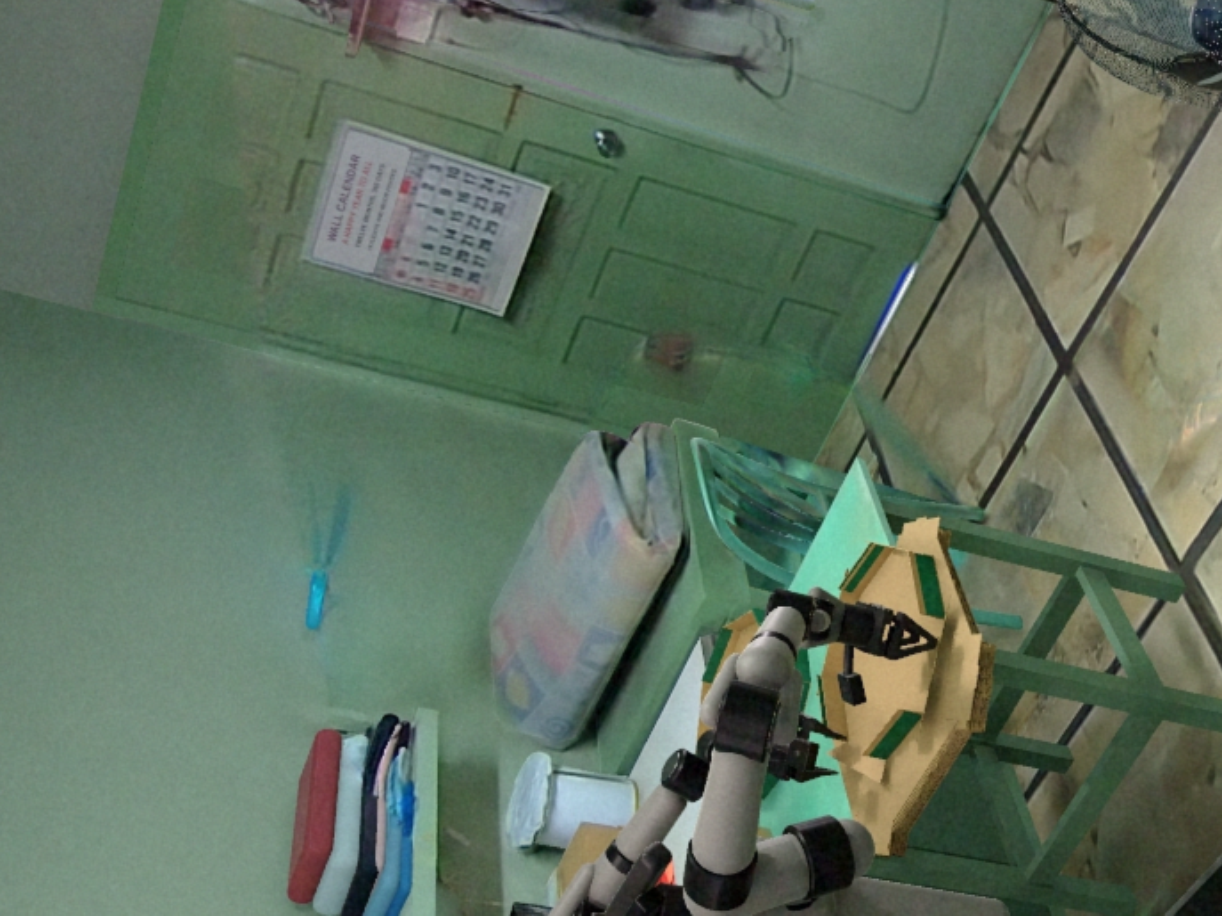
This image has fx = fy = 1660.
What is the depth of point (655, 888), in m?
2.161
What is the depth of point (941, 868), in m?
2.918
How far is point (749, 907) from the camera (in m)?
2.073
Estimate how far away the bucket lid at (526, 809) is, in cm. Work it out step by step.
True size: about 20.6 cm
Opposite edges: (516, 851), (540, 752)
Size in the image = sqrt((540 - 516)^2 + (851 - 752)^2) = 102 px
Depth = focal length * true size / size in the image = 1660 * 20.6 / 102 = 335.3 cm
